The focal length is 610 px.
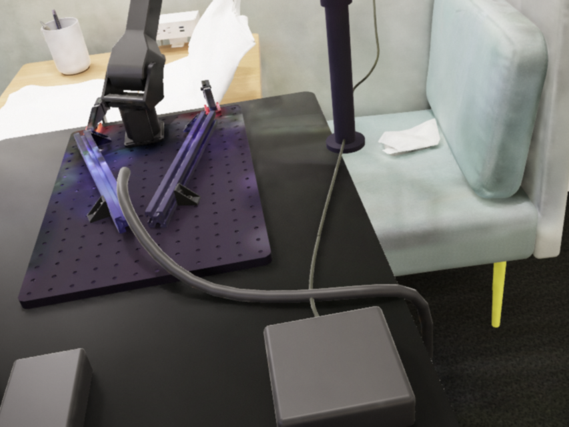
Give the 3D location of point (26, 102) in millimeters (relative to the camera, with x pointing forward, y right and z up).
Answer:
(1474, -616, 265)

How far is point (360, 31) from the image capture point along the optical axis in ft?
5.792

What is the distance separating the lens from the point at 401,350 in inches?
24.06

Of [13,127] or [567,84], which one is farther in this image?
[13,127]

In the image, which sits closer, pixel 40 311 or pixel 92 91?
pixel 40 311

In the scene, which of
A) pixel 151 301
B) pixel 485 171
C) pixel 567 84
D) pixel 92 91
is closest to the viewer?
pixel 151 301

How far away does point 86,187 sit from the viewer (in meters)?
0.929

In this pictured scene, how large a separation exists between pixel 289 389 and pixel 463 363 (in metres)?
1.217

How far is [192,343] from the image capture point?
2.142 feet

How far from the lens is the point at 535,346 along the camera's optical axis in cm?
164.7

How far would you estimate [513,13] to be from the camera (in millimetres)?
1290

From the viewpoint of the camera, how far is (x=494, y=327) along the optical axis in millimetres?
1719

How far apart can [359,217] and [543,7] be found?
2.249 ft

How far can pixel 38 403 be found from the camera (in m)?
0.565

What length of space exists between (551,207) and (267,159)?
729mm

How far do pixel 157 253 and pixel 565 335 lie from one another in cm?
134.7

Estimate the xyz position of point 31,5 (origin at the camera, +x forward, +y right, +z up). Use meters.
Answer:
(1.700, -0.697, 0.574)
